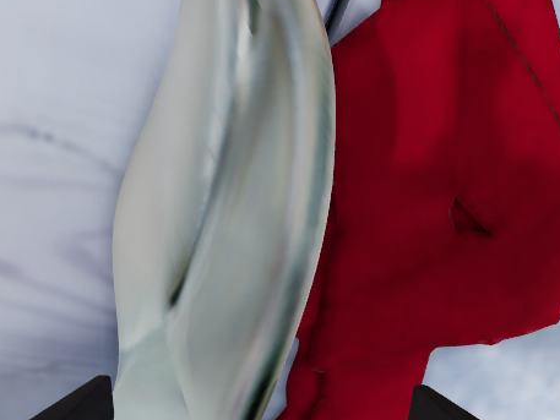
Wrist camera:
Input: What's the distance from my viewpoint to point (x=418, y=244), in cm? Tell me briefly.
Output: I'd estimate 26.7 centimetres.
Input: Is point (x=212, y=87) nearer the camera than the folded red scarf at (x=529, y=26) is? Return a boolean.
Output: true
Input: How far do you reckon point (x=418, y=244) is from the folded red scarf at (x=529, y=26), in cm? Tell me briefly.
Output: It's about 15.8 centimetres.
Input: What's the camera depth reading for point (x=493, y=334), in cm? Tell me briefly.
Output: I'd estimate 33.0 centimetres.
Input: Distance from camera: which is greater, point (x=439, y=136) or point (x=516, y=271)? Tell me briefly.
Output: That's point (x=516, y=271).
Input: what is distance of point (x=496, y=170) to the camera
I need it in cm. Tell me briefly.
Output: 27.9 centimetres from the camera.
